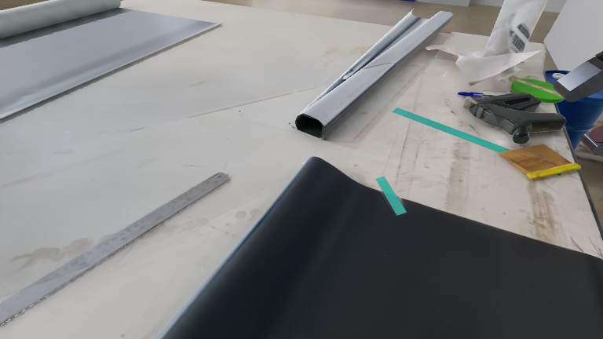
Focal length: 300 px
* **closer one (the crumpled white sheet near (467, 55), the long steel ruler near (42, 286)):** long steel ruler
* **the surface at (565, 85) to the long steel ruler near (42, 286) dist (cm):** 69.6
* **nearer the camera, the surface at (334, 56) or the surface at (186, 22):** surface at (334, 56)
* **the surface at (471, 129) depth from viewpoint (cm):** 58.9
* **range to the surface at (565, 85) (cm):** 40.9
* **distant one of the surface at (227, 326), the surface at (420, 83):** surface at (420, 83)
